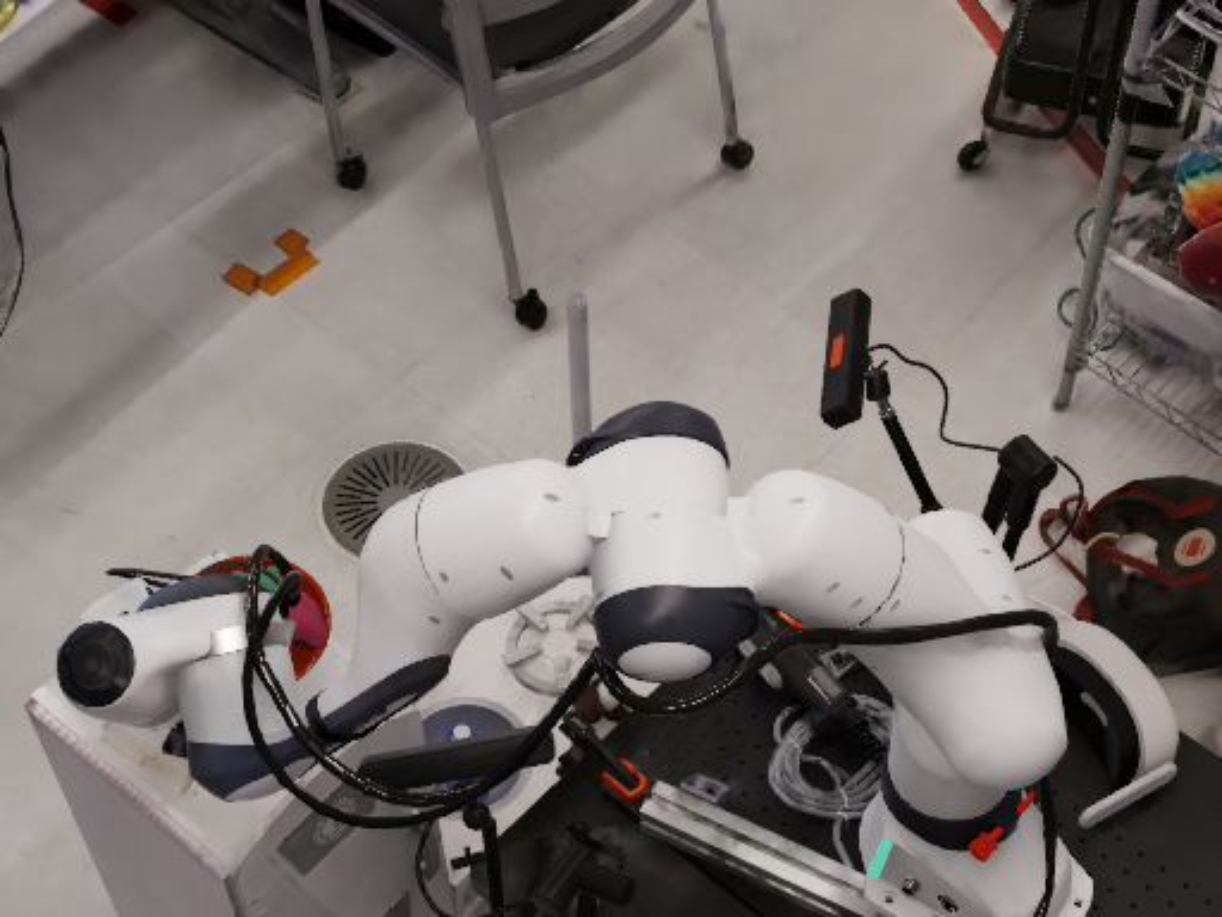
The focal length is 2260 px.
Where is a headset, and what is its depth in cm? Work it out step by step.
Pixel: (1118, 698)
Opposite edges: (1103, 628), (1133, 800)
Size in the image = sqrt((1133 - 1103)^2 + (800 - 628)^2) = 175 px
True size ≈ 17.6 cm
Depth = focal length * true size / size in the image = 2260 * 17.6 / 175 = 227.3 cm
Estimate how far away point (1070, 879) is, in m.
2.08
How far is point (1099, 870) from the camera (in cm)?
217.8
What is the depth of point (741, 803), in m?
2.23
